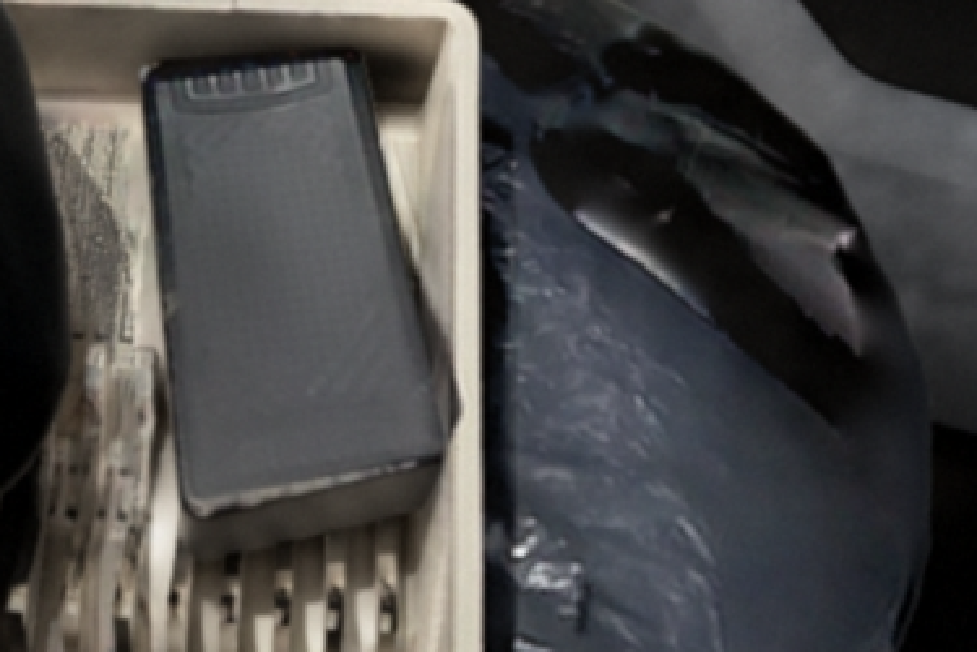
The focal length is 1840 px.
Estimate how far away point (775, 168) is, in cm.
105.3
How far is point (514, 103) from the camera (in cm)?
106.5
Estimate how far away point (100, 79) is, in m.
1.030
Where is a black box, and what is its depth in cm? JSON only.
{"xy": [347, 379], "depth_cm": 88.6}
